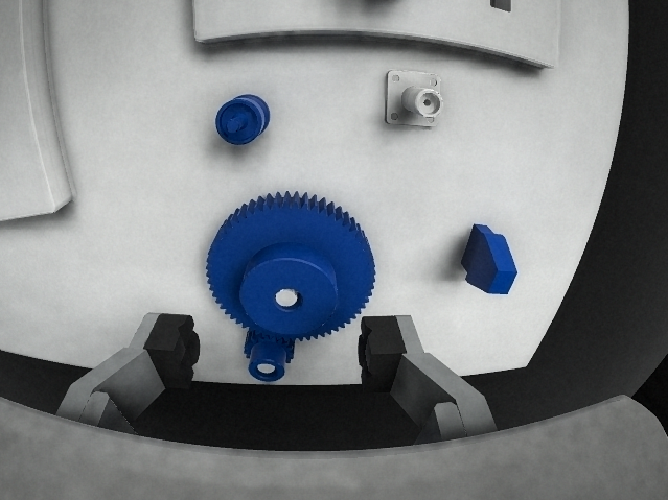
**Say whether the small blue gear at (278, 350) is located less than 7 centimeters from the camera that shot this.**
Nope

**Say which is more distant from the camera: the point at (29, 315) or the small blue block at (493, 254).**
The point at (29, 315)

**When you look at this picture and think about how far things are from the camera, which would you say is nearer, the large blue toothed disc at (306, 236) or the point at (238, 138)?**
The point at (238, 138)

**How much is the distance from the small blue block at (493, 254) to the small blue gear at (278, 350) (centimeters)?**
9.2 centimeters

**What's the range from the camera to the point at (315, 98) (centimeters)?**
9.5 centimeters

